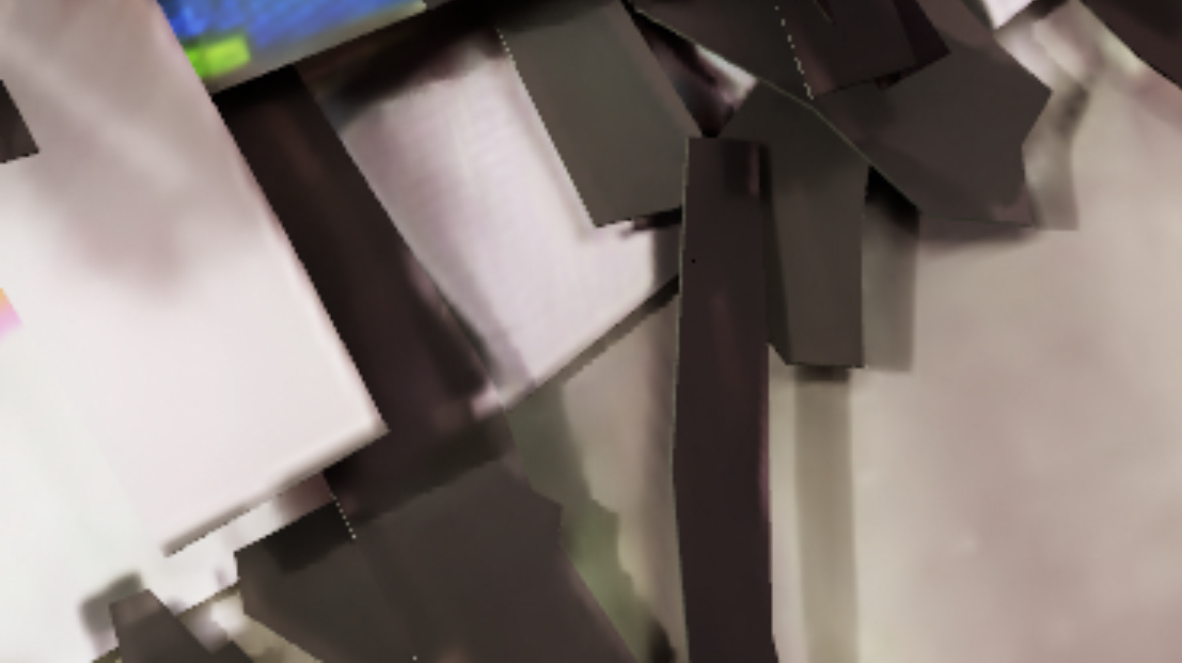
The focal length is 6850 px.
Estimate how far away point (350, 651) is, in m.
0.611
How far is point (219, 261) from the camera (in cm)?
61.4
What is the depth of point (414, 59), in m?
0.631
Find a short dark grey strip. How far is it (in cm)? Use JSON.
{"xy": [565, 4], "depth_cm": 63.0}
